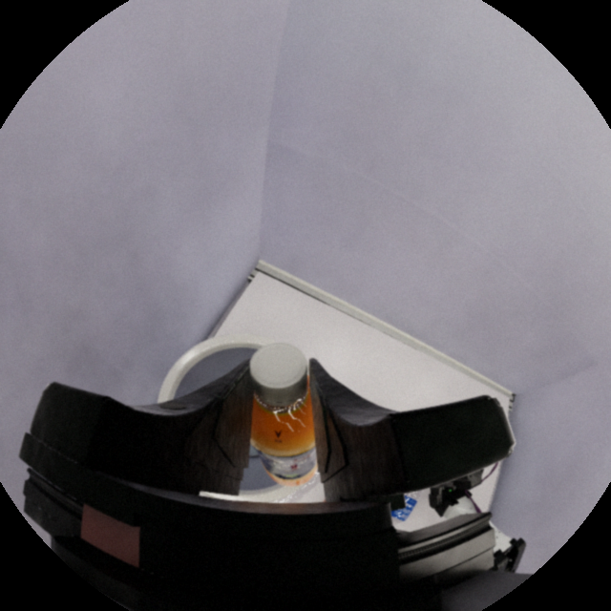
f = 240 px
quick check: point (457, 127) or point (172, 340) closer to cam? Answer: point (457, 127)
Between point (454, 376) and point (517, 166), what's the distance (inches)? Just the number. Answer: 26.9
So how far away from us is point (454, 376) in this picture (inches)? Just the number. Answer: 27.8
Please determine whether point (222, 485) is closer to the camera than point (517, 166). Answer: yes
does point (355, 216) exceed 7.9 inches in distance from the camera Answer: yes
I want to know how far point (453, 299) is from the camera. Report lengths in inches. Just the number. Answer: 21.5
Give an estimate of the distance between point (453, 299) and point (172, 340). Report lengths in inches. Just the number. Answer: 26.8
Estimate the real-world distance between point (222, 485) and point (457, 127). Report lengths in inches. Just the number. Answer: 19.0
